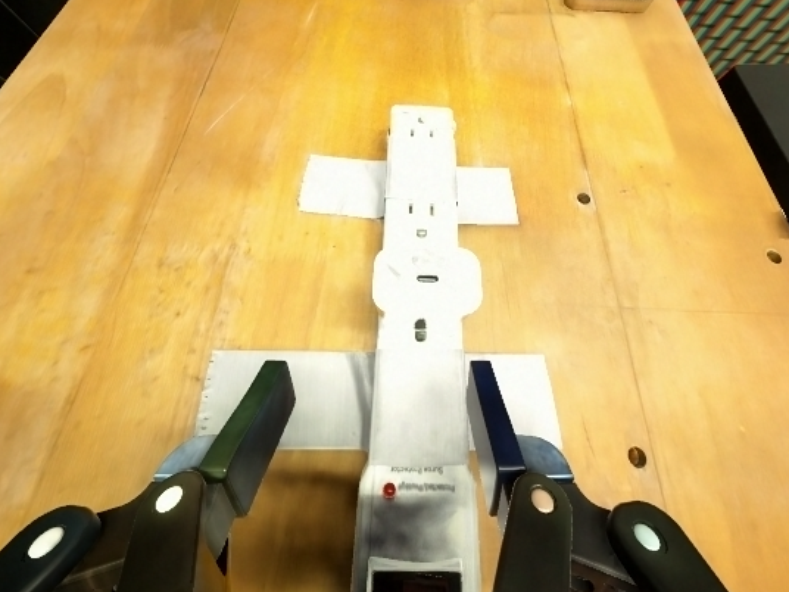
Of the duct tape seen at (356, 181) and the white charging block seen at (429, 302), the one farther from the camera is the duct tape.
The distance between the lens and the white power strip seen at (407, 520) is 5 inches.
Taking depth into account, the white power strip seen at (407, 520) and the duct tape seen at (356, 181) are 7 inches apart.
